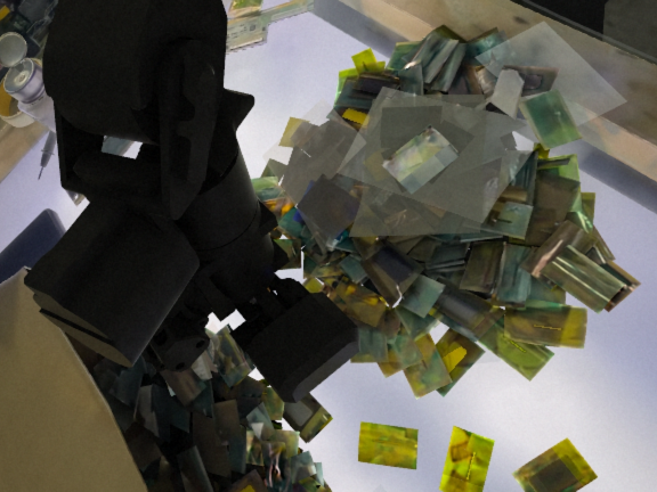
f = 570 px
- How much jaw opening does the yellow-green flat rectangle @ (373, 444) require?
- approx. 2.7 centimeters
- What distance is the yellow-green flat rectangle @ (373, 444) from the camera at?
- approx. 40.6 centimeters
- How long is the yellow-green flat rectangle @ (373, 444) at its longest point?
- approx. 4.1 centimeters
